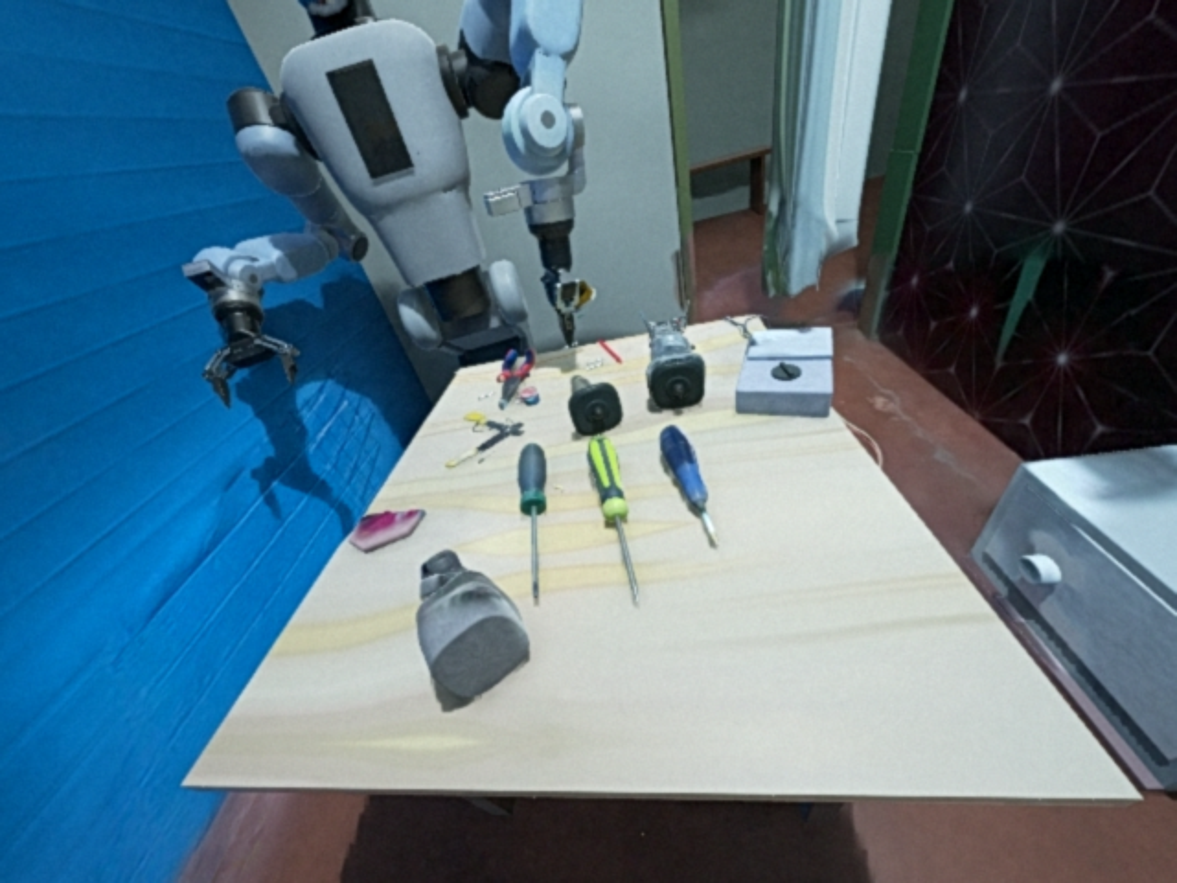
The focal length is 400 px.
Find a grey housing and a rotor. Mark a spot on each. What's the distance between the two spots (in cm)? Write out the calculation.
Grey housing: at (477, 633), depth ≈ 29.0 cm
Rotor: at (593, 418), depth ≈ 53.6 cm
Offset in the image plane ≈ 19.3 cm
Depth offset = 53.6 − 29.0 = 24.6 cm
Straight-line distance = √(offset in the image plane² + depth offset²) = √(19.3² + 24.6²) = 31.3 cm
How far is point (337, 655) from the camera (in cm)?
37.4
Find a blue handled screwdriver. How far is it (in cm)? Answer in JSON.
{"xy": [677, 442], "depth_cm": 44.4}
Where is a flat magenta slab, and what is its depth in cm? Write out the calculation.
Location: (368, 541)
Edges: (347, 542), (424, 511)
Apparent size = √((424 − 347)² + (542 − 511)²) = 83 px
Physical size ≈ 9.7 cm
Distance = focal length × physical size ÷ apparent size = 400 × 9.7 ÷ 83 = 46.7 cm
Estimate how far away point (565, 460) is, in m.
0.524
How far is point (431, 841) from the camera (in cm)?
64.4
